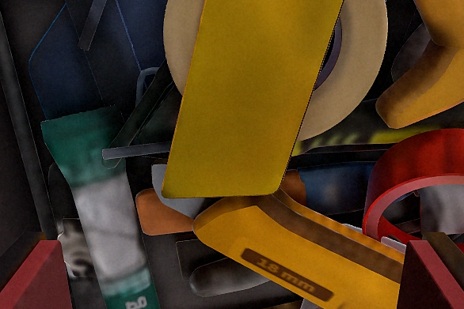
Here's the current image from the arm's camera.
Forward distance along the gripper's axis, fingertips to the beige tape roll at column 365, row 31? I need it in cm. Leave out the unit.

8.6

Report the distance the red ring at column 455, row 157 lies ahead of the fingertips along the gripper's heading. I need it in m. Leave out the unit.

0.088

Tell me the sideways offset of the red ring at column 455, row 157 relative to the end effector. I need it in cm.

right: 7.9

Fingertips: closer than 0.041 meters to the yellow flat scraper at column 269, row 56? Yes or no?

No.

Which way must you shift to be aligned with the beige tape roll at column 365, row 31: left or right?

right

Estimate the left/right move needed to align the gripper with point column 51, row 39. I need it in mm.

left: 81

